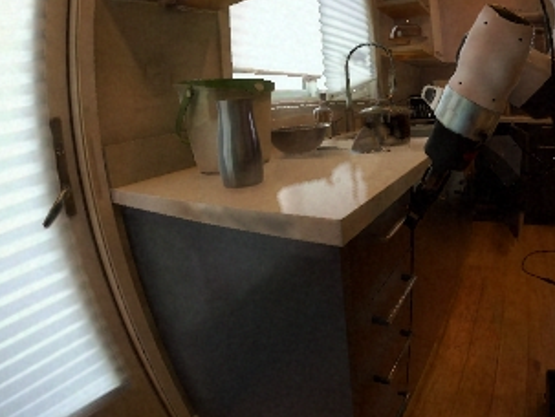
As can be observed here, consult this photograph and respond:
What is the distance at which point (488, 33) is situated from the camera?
11.49 inches

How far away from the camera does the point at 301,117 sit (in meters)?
1.369

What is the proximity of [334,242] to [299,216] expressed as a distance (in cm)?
5.5

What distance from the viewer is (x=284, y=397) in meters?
0.626

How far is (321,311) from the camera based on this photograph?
0.477 m

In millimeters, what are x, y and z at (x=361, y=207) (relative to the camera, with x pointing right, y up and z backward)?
(110, 1, -427)

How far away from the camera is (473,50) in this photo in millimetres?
315

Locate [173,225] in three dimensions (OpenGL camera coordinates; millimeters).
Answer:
(-213, -37, -656)

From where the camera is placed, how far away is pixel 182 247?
65.9 centimetres

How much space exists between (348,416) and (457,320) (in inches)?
45.56

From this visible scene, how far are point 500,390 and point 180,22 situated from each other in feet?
5.522

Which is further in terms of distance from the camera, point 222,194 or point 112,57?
point 112,57

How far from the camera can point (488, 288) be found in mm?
1582

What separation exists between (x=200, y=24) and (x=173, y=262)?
28.27 inches

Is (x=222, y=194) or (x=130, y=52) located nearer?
(x=222, y=194)

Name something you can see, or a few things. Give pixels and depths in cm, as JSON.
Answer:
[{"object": "silver pot", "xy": [394, 132], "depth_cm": 91.1}, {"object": "metallic tumbler", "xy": [244, 156], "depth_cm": 58.5}, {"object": "steel bowl", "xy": [304, 134], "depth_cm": 91.1}, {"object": "drawer", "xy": [372, 399], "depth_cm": 60.2}]

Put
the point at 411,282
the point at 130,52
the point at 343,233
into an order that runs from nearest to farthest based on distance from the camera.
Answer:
1. the point at 343,233
2. the point at 411,282
3. the point at 130,52

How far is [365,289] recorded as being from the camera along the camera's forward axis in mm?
509
